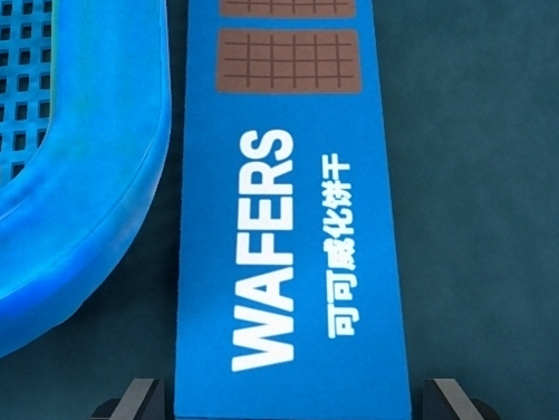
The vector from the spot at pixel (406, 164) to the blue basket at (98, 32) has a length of 13.0 centimeters.
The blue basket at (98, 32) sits 9.6 centimeters from the camera.
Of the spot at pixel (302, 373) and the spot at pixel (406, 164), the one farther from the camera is the spot at pixel (406, 164).
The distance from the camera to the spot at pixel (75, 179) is 8.4 centimeters.
